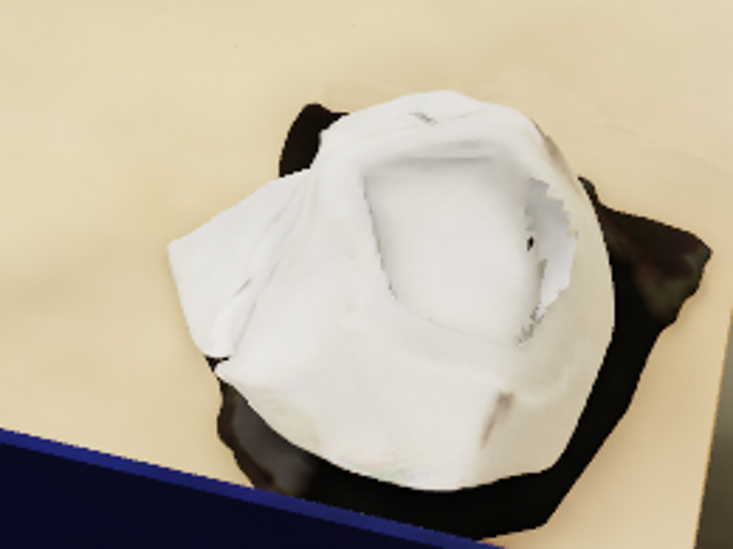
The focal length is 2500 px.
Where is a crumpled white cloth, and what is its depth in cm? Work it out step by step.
Pixel: (384, 263)
Endpoints: (293, 225), (598, 368)
Size in pixels = √((598 - 293)² + (368 - 225)²) = 337 px
Physical size ≈ 22.3 cm
Distance = focal length × physical size / size in pixels = 2500 × 22.3 / 337 = 165.4 cm
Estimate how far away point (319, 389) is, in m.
1.604
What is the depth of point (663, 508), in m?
1.657
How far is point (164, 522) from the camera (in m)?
1.182
